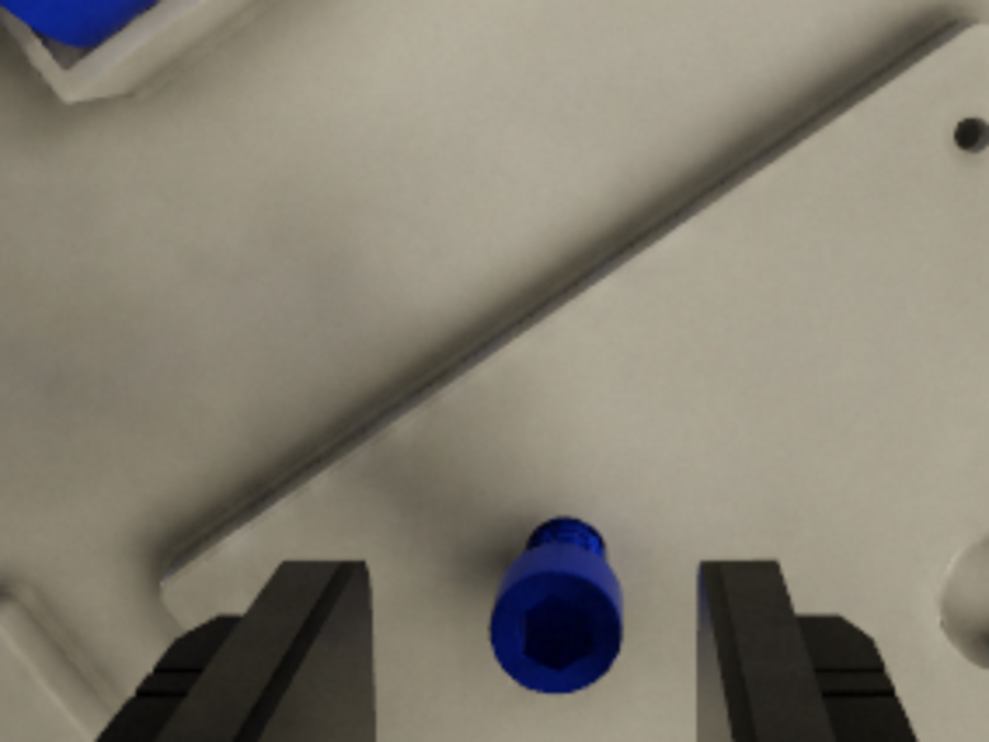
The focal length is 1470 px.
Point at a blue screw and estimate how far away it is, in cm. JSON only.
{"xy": [541, 618], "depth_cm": 14.5}
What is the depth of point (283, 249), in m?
0.161
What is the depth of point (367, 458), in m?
0.158
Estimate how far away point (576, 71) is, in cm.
15.8
